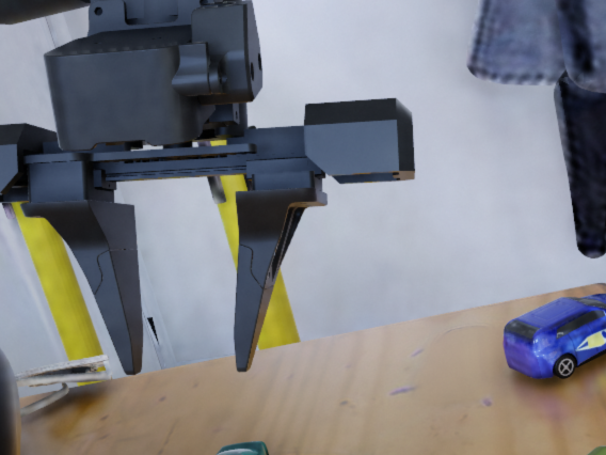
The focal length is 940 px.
**If I'm looking through this camera, how far away is the blue toy car near (564, 323)? Round it.**
approx. 16 inches

**If I'm looking through this camera, how far away is point (78, 294)? Round it.**
approx. 65 inches

**If I'm looking through this camera, how far away is point (594, 93)? Round it.**
approx. 85 inches

**If I'm looking through this camera, how far away is point (525, 451)? Round it.**
approx. 14 inches

**If I'm looking through this camera, how far away is point (605, 11)? Round it.**
approx. 78 inches

